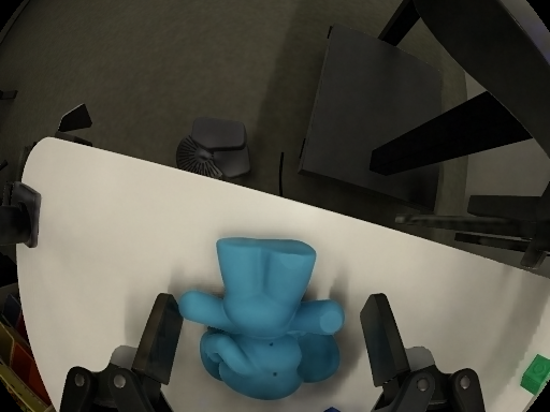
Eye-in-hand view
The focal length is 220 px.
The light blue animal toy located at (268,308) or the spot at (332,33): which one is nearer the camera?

light blue animal toy located at (268,308)

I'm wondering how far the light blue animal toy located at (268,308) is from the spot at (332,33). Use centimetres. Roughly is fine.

95

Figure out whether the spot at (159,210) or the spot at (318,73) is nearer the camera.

spot at (159,210)

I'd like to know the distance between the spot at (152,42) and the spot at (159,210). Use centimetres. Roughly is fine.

127

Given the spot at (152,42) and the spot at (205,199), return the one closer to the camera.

spot at (205,199)

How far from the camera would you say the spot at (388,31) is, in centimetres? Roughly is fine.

62

